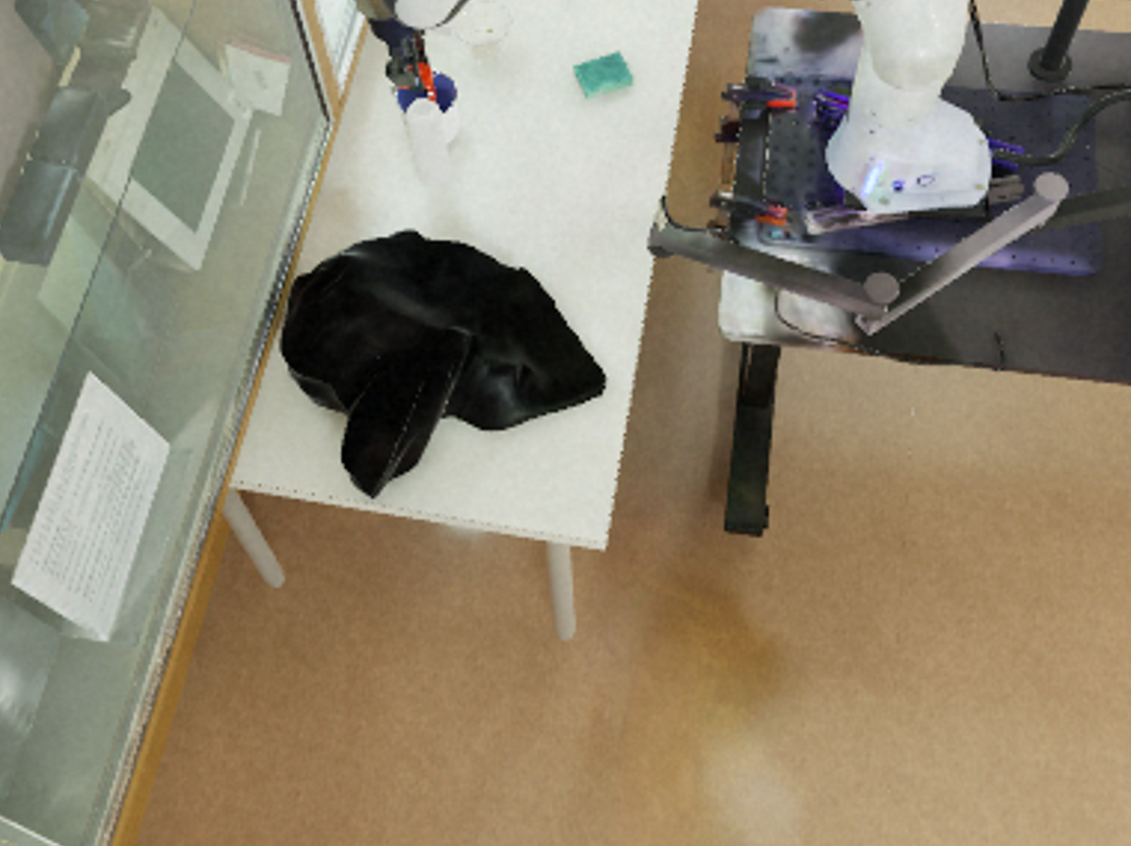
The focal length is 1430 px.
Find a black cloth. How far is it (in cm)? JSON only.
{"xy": [375, 354], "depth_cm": 196.1}
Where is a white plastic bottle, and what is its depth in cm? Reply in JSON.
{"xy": [434, 173], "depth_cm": 221.8}
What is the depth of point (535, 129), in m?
2.28
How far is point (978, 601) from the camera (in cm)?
260.7
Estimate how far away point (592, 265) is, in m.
2.15
